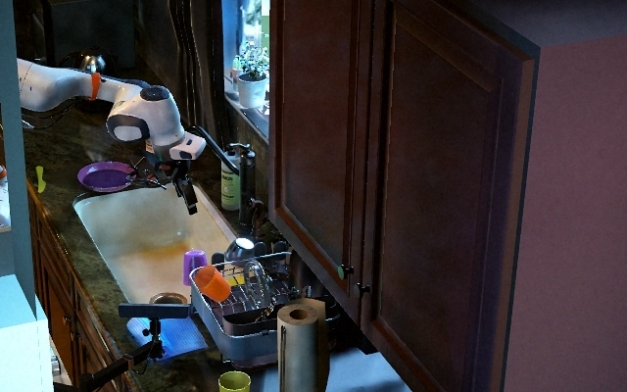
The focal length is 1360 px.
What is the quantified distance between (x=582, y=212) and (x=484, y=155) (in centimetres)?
17.5

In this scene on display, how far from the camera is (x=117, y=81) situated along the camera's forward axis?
3.36 meters

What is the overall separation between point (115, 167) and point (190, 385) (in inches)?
47.23

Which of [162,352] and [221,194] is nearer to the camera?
[162,352]

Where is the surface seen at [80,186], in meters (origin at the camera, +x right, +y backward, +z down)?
(-0.731, -4.264, -0.029)

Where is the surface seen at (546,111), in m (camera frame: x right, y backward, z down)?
(0.336, -1.962, -0.123)

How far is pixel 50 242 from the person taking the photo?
4.18 metres

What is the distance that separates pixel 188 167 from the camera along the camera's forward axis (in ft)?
11.05

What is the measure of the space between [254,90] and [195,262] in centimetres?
71.1

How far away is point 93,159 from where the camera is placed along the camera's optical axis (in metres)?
4.43

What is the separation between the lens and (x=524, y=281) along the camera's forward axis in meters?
2.10

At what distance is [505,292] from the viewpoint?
2.11 m

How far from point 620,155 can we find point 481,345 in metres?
0.38

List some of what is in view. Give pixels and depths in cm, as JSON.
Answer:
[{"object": "paper towel roll", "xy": [313, 321], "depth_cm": 311.0}, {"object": "white pot", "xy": [258, 84], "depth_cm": 411.2}, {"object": "purple plate", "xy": [116, 173], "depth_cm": 433.7}]

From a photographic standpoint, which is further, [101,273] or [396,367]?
[101,273]

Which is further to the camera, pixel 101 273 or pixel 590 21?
pixel 101 273

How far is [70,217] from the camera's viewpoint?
13.424 ft

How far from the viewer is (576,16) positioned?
6.624ft
